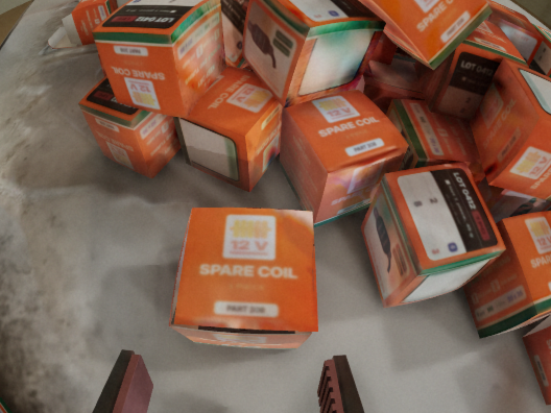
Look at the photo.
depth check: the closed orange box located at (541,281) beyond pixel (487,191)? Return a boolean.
false

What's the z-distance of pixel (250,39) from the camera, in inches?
6.2 inches

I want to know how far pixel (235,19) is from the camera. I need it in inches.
6.9 inches

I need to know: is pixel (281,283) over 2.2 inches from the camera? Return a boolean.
true

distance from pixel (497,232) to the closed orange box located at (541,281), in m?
0.033 meters

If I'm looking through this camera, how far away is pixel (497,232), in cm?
12.7 centimeters

